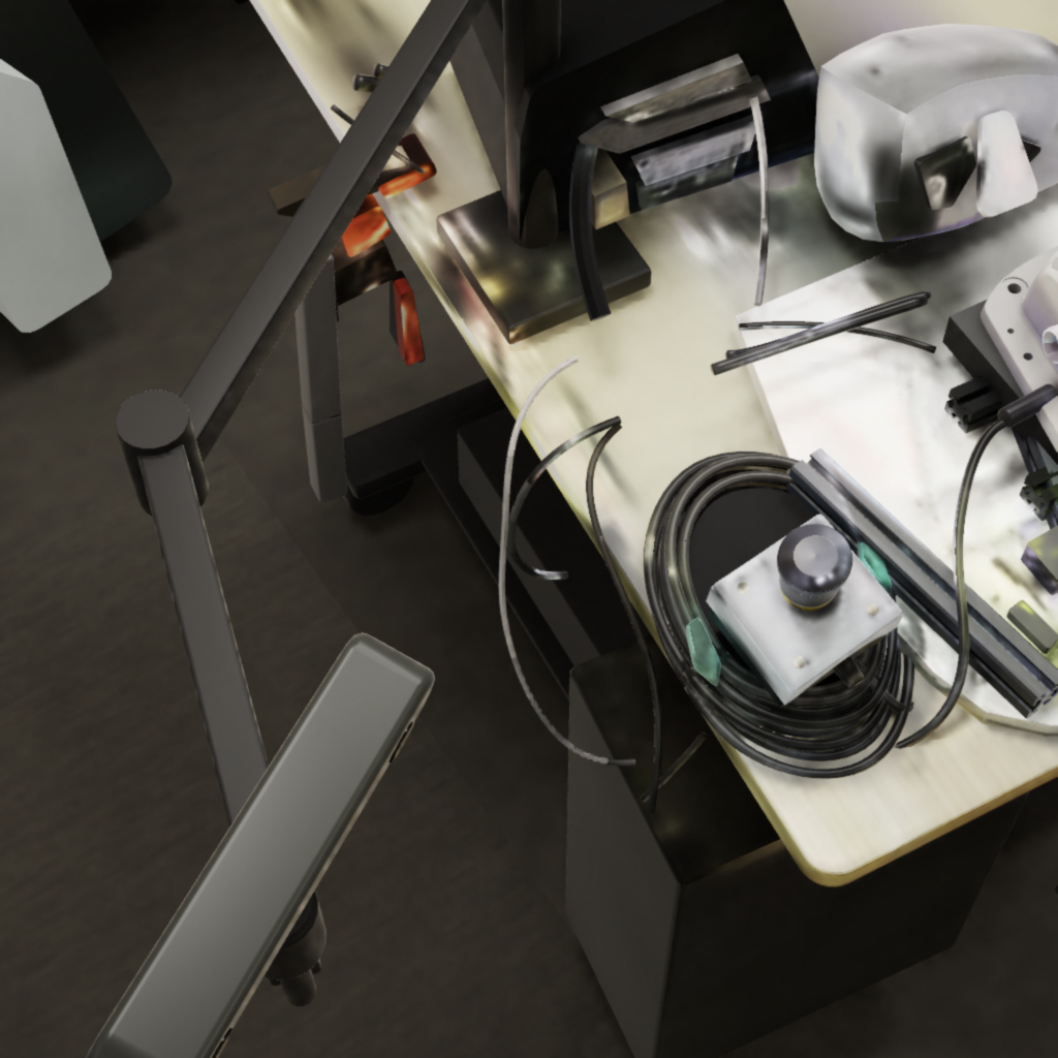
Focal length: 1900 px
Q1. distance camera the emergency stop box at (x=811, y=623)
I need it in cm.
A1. ~104.9 cm

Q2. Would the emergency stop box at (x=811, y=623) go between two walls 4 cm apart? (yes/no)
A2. no

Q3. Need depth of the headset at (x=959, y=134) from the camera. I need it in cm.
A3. ~123.0 cm

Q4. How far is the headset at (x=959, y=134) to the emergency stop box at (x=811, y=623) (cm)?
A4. ~37.7 cm

